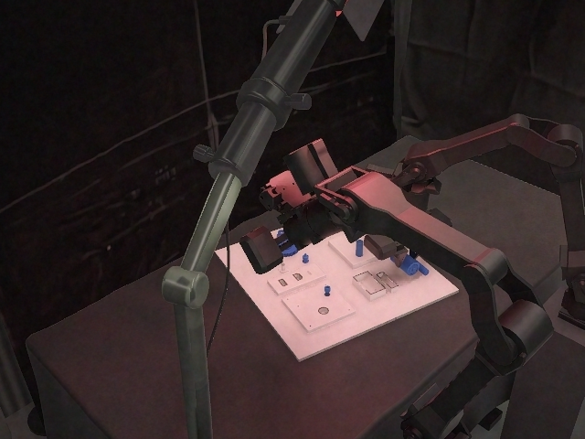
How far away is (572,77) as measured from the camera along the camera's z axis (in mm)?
2032

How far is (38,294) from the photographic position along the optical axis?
170.4 centimetres

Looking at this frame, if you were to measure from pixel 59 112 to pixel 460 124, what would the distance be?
1.468m

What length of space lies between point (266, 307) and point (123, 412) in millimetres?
346

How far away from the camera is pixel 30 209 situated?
1597 millimetres

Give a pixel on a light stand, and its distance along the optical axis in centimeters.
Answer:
[260, 119], 60.6 centimeters

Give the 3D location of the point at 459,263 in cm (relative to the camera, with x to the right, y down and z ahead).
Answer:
(19.4, 5.1, 77.1)

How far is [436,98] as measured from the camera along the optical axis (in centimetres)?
246.8

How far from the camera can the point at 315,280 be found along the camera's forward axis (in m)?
1.401

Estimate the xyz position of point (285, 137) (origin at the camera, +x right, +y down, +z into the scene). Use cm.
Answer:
(-2.3, -27.9, 226.3)

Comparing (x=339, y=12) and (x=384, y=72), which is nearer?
(x=339, y=12)

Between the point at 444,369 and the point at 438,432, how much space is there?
0.315m

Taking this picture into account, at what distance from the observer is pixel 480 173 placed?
1768mm

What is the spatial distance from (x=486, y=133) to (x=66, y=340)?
875mm

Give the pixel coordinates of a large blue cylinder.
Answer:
(412, 269)

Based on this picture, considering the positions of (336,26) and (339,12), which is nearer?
(339,12)

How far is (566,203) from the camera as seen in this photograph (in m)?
1.169

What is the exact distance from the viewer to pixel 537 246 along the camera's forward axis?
1503mm

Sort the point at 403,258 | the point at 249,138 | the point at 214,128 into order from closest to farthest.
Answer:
1. the point at 249,138
2. the point at 403,258
3. the point at 214,128
